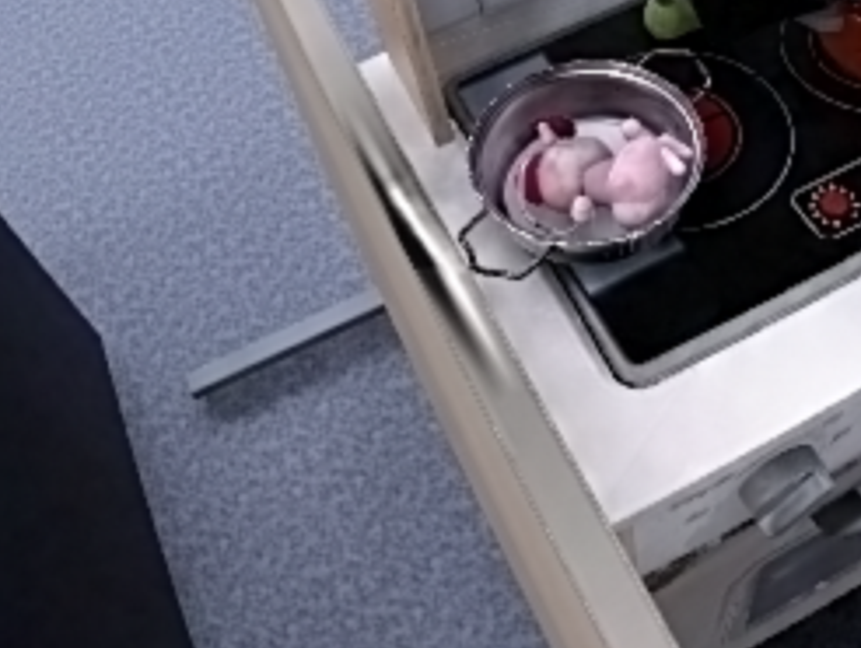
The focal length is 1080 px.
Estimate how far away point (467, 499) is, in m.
1.07
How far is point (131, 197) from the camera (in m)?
1.38
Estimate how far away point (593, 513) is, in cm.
23.3
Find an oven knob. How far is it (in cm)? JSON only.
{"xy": [778, 478], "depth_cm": 42.0}
